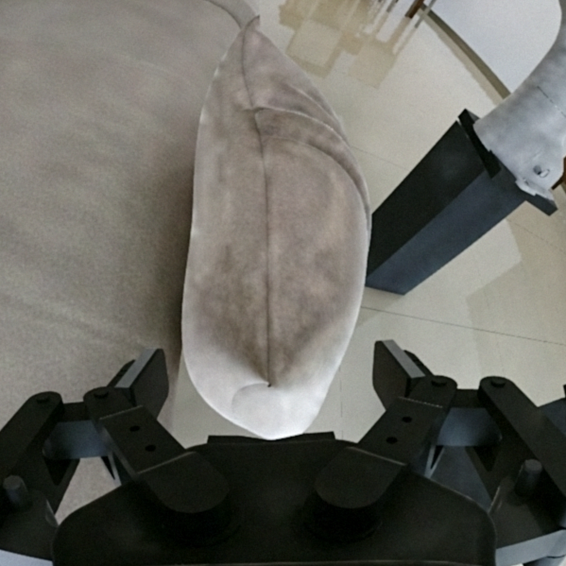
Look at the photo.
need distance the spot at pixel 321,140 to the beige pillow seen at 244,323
approx. 10.8 centimeters
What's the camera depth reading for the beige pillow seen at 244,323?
approx. 11.5 centimeters
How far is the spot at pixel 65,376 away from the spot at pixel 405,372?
approx. 16.8 centimeters
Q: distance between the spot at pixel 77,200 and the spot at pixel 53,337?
approx. 9.6 centimeters
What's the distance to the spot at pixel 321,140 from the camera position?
approx. 17.4 centimeters
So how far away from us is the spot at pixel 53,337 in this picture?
approx. 17.2 centimeters
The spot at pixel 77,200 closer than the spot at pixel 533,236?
yes
